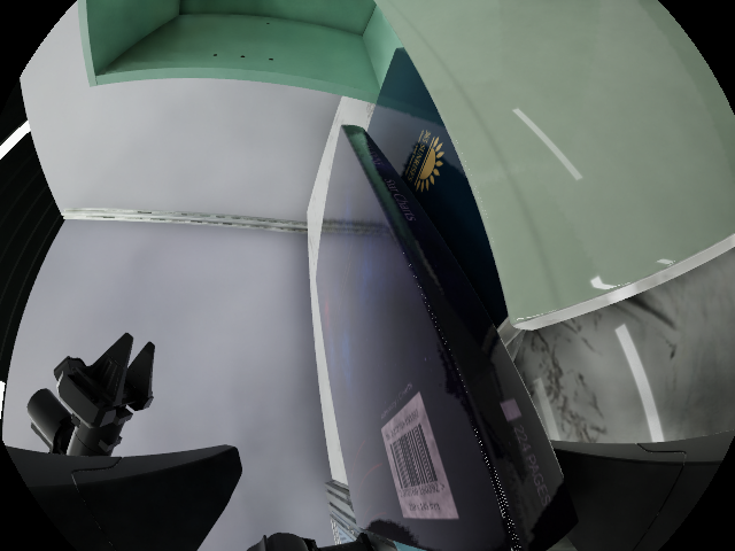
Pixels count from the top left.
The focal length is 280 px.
What distance separates the dark purple book located at (502, 486) from point (363, 87) in centimeters? Digits only.
Answer:
29.7
whether the dark purple book located at (502, 486) is farther from the viewer than point (363, 87)
Yes or no?
Answer:
No.
I want to know how far point (381, 342) is from the camera. [centimeters] Digits only.
Answer:
8.7
Distance between point (149, 451) and point (411, 308) please
[centimeters] Digits only.
Answer:
67.1
Find the distance between point (411, 308) and the camera. [centimeters] Digits only.
Answer:
6.9
